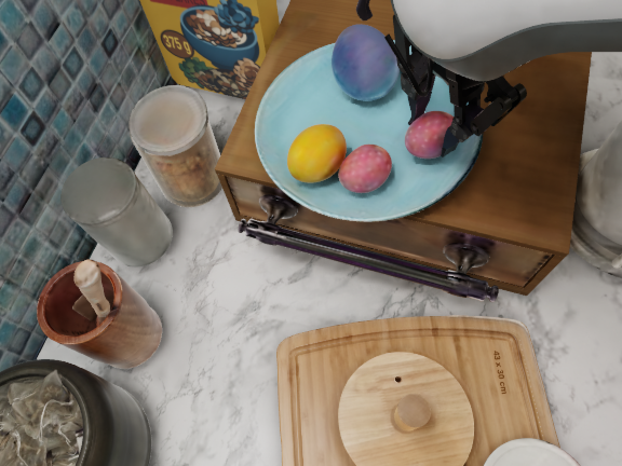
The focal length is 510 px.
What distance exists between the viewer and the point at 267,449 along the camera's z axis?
1.943ft

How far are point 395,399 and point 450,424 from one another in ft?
0.200

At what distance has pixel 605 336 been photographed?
0.631 meters

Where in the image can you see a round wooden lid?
[402, 430]

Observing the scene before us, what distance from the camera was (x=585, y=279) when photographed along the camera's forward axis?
0.662 meters

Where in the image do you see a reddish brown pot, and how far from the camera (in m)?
(115, 341), 0.540 m

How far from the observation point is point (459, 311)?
65.3 centimetres

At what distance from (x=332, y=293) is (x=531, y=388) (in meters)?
0.253

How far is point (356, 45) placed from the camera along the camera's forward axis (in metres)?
0.598

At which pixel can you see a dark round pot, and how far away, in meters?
(129, 435), 0.528 meters

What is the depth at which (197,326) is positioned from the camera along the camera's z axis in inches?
26.01

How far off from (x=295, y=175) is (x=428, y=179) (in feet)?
0.487

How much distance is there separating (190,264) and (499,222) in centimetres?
39.6

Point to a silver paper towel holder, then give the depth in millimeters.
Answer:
[598,256], 660 millimeters

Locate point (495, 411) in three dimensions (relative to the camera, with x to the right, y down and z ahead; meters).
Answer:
(0.203, 0.198, 0.581)

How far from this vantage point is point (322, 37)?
689 mm

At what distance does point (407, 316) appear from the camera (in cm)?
65.3

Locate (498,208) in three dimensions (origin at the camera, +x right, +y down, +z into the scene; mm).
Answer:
(201, -26, 563)

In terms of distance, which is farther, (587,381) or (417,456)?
(587,381)

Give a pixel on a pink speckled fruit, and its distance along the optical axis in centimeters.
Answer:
(423, 147), 55.5 centimeters

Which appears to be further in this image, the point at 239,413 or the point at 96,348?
the point at 239,413

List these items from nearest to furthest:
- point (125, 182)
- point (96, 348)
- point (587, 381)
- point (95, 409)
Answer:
point (95, 409) → point (96, 348) → point (125, 182) → point (587, 381)
